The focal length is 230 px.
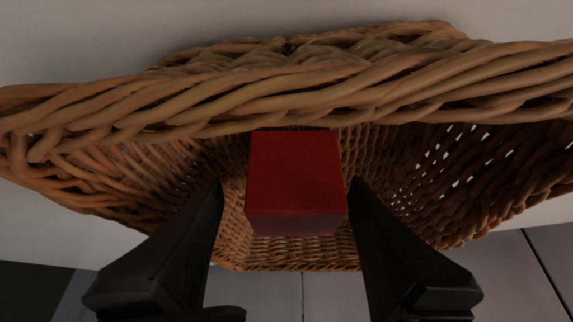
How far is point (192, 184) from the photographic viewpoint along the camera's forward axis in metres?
0.154

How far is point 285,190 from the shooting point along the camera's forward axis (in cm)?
11.0

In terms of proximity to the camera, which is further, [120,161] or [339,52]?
[120,161]

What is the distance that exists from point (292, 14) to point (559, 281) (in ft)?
1.550

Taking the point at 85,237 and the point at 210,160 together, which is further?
the point at 85,237

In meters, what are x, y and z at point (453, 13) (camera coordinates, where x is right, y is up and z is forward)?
(0.070, 0.062, 0.095)

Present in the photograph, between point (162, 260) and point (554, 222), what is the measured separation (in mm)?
467

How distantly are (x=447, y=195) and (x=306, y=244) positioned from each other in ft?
0.642

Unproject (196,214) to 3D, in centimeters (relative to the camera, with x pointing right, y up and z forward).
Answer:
(-4.2, -2.5, 10.4)

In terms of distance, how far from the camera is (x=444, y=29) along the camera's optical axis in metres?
0.087

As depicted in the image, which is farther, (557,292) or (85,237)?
(85,237)

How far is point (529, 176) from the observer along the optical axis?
8.8cm

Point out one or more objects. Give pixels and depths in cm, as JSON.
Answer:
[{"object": "red cube", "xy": [281, 184], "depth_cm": 11.2}]

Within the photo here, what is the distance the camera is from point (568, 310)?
289mm

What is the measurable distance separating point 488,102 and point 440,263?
0.193 ft

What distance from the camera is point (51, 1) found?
94mm

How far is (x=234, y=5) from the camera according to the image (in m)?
0.094

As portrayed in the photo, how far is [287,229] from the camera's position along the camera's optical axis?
131 millimetres
